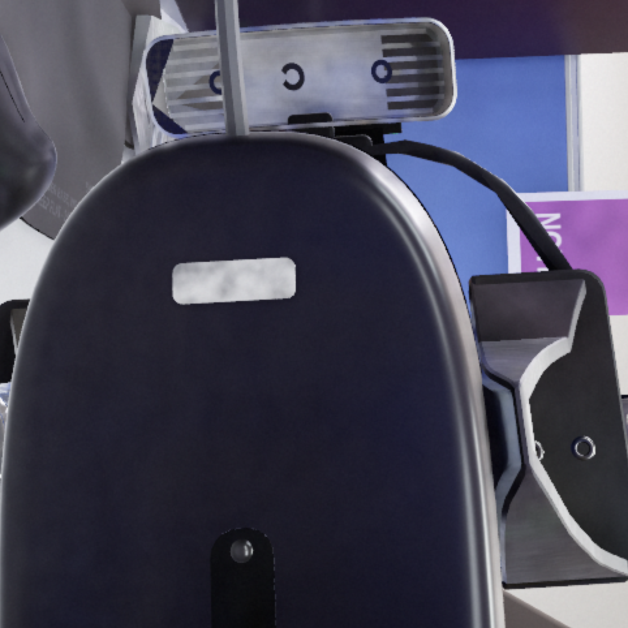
Prompt: Estimate depth: the surface at (364, 310).
Response: 7.8 cm

Prompt: Is the surface at (306, 517) or is the surface at (486, 356) the farther one from the camera?
Response: the surface at (486, 356)

Prompt: How far does the surface at (486, 356) sit from the surface at (306, 517)?
Response: 5.1 cm

Prompt: How much is the distance from the surface at (364, 310) to the surface at (214, 97)?
Response: 12.5 cm

Prompt: What's the depth of the surface at (142, 336) in this frame?
Response: 7.8 cm

